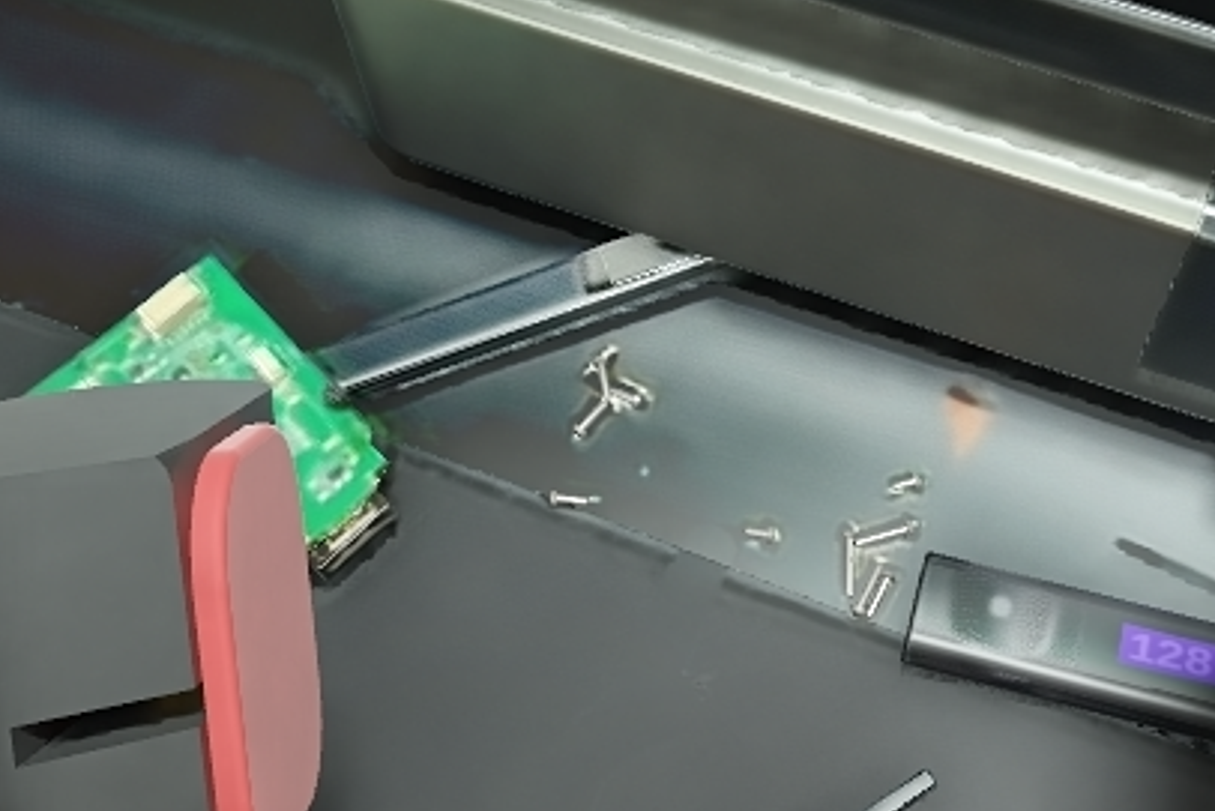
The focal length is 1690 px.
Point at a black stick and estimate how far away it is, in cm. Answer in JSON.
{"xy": [1069, 626], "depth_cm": 28.6}
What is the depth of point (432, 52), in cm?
28.3
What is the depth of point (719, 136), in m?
0.274
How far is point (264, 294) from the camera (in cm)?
32.0
